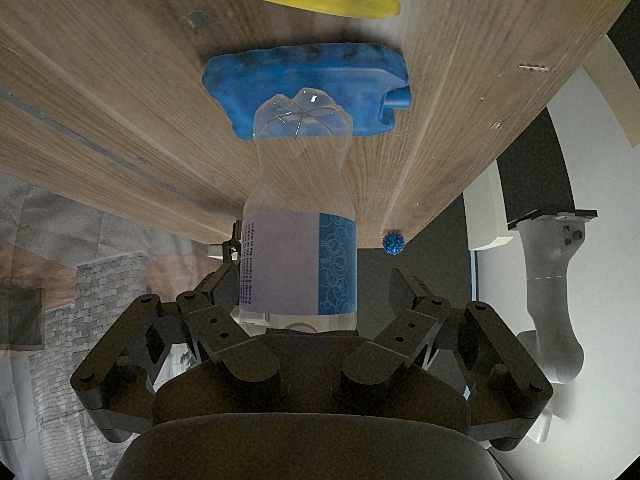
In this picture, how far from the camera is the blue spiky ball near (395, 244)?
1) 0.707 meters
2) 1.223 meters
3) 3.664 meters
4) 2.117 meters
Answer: 1
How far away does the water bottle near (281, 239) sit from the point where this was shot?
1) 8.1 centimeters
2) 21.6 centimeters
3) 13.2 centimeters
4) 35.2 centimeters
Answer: 3
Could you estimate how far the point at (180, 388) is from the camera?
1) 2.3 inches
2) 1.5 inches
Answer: 1
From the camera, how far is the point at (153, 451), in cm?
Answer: 2.3 centimeters.
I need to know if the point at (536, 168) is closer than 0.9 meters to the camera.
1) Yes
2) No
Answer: 1
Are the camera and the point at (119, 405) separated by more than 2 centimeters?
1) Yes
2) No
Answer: 1
